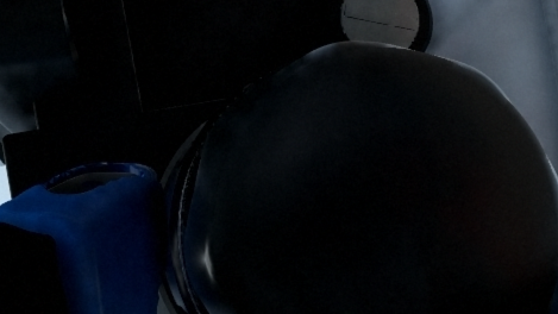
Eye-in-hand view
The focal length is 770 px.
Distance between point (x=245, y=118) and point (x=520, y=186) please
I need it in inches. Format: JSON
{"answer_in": 1.1}
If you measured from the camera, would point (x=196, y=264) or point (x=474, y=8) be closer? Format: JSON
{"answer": "point (x=196, y=264)"}
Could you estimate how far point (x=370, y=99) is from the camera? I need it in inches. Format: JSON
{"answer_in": 3.0}
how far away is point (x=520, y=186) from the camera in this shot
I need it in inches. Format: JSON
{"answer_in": 3.0}
